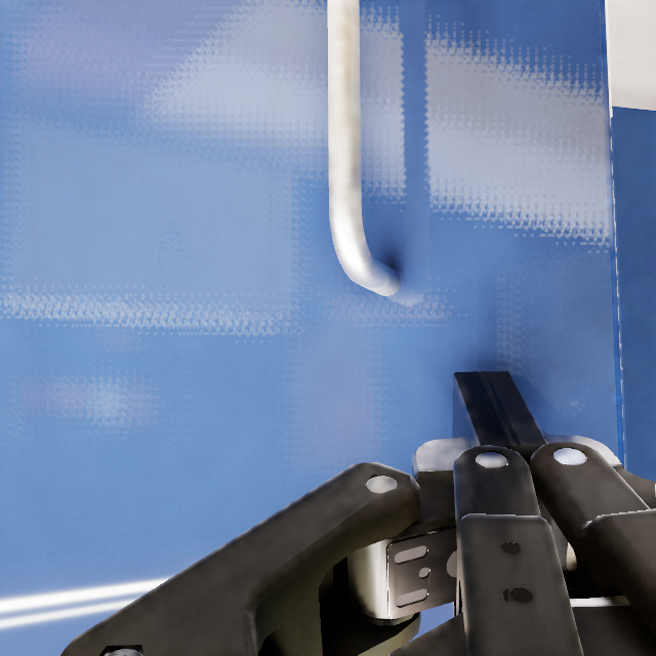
<question>Which sits further from the lens, pixel (563, 327) or pixel (626, 508)?</question>
<answer>Pixel (563, 327)</answer>
<question>Estimate how far from the lens pixel (212, 166) is. I need it in millimetres.</question>
<answer>Approx. 212 mm</answer>
<question>pixel (388, 587) or pixel (278, 158) nearer to camera</question>
<answer>Pixel (388, 587)</answer>
